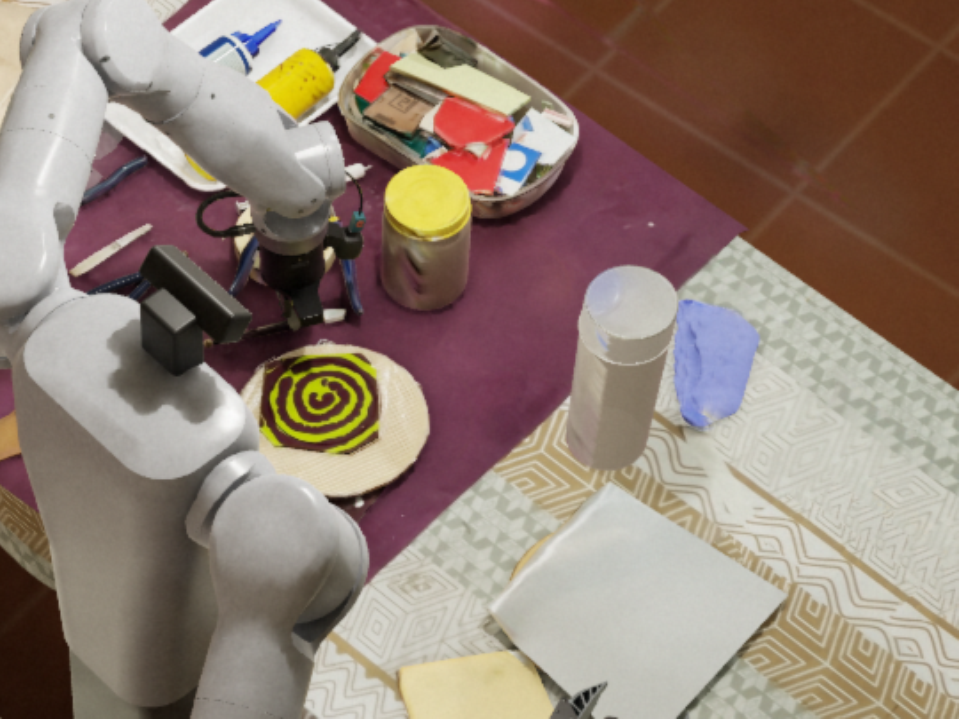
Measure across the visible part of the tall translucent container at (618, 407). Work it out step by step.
Physical size ~ 8.5 cm
Edges: (570, 399), (653, 413)
Size in the image = sqrt((653 - 570)**2 + (413 - 399)**2) = 84 px
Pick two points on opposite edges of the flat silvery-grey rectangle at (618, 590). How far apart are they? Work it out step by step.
Physical size ~ 21.8 cm
Edges: (555, 532), (713, 677)
Size in the image = sqrt((713 - 555)**2 + (677 - 532)**2) = 214 px
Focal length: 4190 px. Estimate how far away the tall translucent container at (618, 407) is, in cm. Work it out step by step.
Depth = focal length * physical size / size in the image = 4190 * 8.5 / 84 = 424.0 cm
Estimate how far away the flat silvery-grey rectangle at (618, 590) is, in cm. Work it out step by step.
Depth = focal length * physical size / size in the image = 4190 * 21.8 / 214 = 426.8 cm
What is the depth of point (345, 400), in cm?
432.6
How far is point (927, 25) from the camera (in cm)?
566.1
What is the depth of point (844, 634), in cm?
416.5
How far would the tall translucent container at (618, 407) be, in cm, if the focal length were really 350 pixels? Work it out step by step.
Depth = focal length * physical size / size in the image = 350 * 8.5 / 84 = 35.4 cm
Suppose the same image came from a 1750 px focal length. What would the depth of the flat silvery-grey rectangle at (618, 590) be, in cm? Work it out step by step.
Depth = focal length * physical size / size in the image = 1750 * 21.8 / 214 = 178.3 cm
